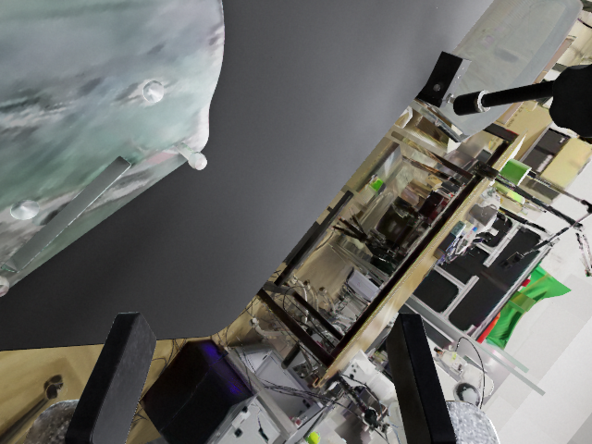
With respect to the fingers, pixel (329, 94) is located on the right.
The side-to-side move that centers the gripper on pixel (289, 75) is 0.004 metres to the right.
Along the gripper's pointing direction, pixel (360, 76) lies ahead of the fingertips by 0.322 metres.
In the gripper's forward direction, the gap from the tips to pixel (289, 75) measures 0.239 metres.
The forward offset of pixel (329, 94) from the gripper's fingertips along the gripper's pointing direction is 0.286 metres.
